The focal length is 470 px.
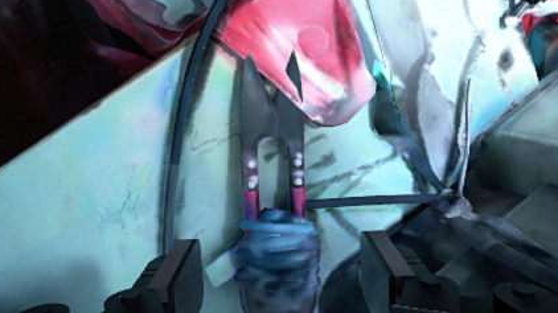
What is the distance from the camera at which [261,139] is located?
0.604 ft

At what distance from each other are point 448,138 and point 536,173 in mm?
37

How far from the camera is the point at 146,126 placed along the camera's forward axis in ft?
0.592

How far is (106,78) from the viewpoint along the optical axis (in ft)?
1.174

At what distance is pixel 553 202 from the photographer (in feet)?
0.595

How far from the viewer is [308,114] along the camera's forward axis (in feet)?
0.622

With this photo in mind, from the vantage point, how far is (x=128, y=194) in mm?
183

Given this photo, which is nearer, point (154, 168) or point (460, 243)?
point (154, 168)

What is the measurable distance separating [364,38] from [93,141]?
4.55 inches

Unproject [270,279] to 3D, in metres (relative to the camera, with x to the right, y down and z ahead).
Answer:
(-0.003, 0.048, 0.182)

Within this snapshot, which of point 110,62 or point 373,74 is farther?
point 110,62

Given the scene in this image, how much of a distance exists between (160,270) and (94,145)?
0.073 m

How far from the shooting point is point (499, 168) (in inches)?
8.63

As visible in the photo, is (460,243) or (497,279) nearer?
(497,279)

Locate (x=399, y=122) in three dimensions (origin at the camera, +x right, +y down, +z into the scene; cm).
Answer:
(5.2, -1.5, 19.9)

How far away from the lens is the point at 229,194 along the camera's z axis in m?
0.192

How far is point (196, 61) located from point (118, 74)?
181 millimetres
